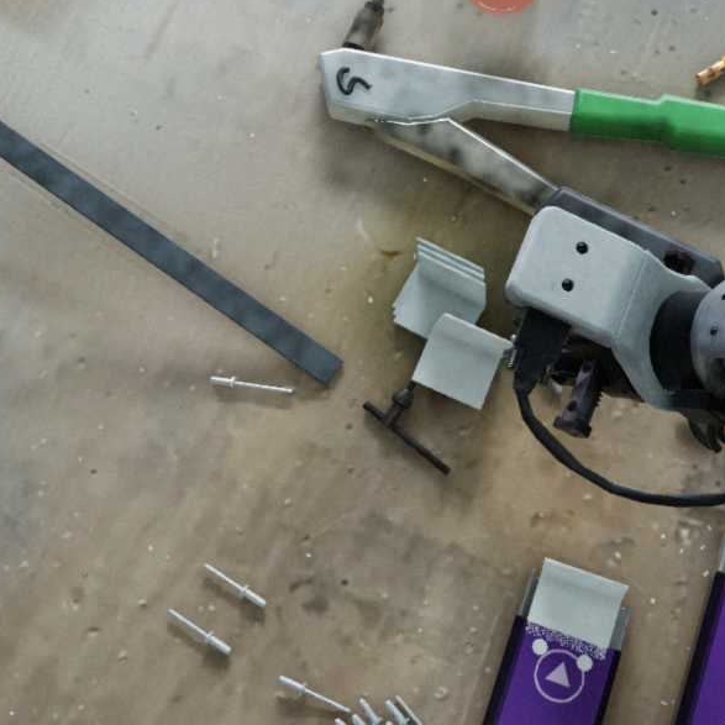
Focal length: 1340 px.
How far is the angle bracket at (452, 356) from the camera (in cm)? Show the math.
Actual size ≈ 4.2 cm
Edges: (426, 345), (493, 375)
Size in the image = sqrt((493 - 426)^2 + (375 - 345)^2) = 73 px
Depth = focal length * actual size / size in the image = 1340 * 4.2 / 73 = 77.1 cm
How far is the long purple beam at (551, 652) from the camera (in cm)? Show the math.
Actual size ≈ 5.4 cm
Edges: (508, 639), (616, 672)
Size in the image = sqrt((616 - 508)^2 + (672 - 639)^2) = 113 px
Depth = focal length * actual size / size in the image = 1340 * 5.4 / 113 = 64.0 cm
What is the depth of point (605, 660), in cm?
67.1
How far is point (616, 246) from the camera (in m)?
0.606
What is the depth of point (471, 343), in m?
0.757
